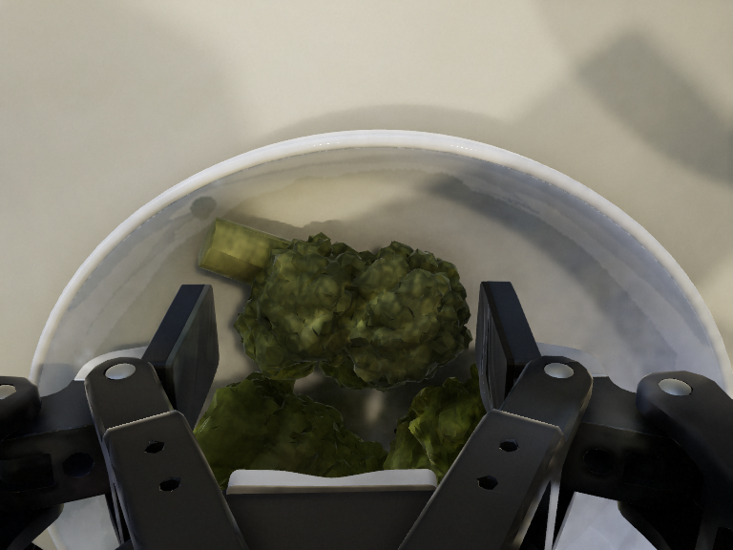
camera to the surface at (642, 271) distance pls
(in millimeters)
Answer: 182 mm
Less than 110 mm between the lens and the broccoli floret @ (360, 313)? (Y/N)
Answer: N
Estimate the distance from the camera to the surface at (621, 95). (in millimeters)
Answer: 205 mm
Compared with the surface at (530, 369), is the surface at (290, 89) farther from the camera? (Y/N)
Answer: Y
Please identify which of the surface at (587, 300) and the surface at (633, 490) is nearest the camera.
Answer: the surface at (633, 490)
